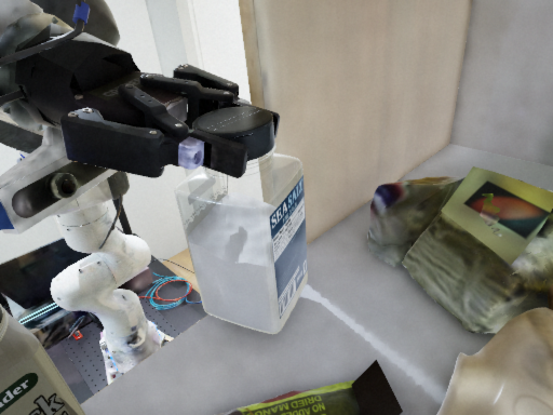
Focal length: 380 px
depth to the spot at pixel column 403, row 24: 422 millimeters
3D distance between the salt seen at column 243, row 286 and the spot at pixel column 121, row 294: 879 millimeters
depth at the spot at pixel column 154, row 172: 229 millimeters
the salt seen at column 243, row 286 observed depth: 286 millimeters
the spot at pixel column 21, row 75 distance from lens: 258 millimeters
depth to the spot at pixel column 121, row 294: 1047 millimeters
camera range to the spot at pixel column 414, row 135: 528 millimeters
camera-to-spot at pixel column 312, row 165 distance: 390 millimeters
